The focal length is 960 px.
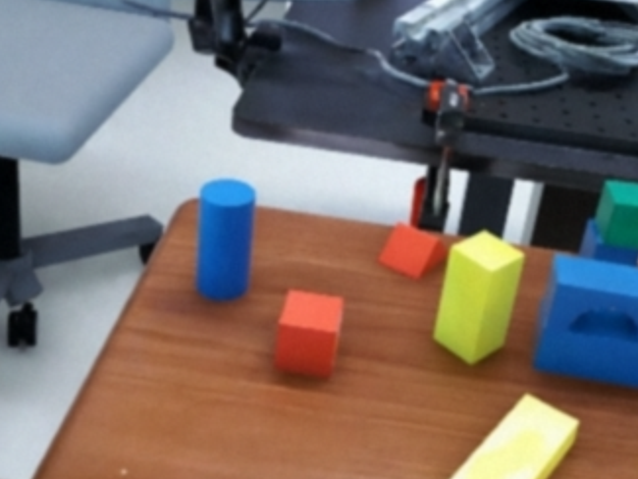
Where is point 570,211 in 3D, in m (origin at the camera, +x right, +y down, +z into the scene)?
(0.212, -0.024, 0.795)

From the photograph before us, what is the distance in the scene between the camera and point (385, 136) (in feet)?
2.307

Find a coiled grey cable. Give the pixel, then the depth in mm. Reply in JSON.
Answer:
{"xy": [617, 36], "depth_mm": 884}

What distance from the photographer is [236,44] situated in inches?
29.65

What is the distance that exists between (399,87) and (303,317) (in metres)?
0.350

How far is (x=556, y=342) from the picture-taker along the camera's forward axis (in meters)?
0.501

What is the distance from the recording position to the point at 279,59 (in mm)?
809

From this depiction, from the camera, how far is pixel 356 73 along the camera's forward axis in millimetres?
800

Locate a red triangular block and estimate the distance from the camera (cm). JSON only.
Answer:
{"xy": [419, 252], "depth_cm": 57.9}

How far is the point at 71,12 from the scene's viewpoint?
163.1cm

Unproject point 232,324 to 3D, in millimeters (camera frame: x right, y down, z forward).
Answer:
(-45, 45, 523)

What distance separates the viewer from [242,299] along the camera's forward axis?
0.543 meters

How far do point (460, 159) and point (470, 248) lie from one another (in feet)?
0.694

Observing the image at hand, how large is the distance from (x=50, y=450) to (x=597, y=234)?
0.336 m

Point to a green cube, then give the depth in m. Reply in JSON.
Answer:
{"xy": [619, 207], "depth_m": 0.558}

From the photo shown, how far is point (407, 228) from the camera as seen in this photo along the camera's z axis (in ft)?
1.924
